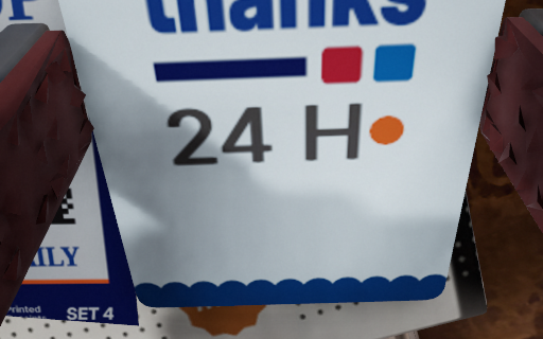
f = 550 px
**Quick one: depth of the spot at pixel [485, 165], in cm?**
28.7 centimeters

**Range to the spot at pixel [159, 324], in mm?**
116 millimeters

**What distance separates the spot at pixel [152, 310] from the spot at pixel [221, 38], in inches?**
2.7 inches

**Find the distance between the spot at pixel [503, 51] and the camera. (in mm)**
68 millimeters

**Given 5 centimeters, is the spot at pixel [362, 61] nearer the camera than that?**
no

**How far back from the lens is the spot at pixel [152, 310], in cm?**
11.6 centimeters

